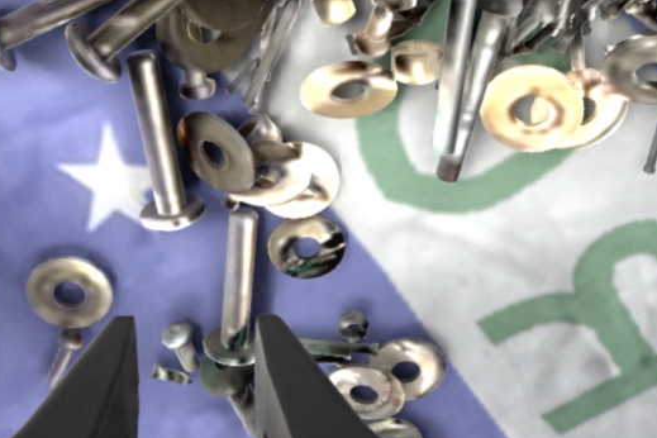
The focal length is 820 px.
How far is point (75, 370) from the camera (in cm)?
9.0
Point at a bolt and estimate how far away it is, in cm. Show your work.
Position in the image: (242, 234)
Edge pixels: (228, 364), (231, 211)
Apparent size = √((231 − 228)² + (364 − 211)²) = 153 px
True size ≈ 3.1 cm
Distance from the camera = focal length × true size / apparent size = 820 × 3.1 / 153 = 16.6 cm
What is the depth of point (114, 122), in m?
0.150
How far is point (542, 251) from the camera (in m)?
0.161
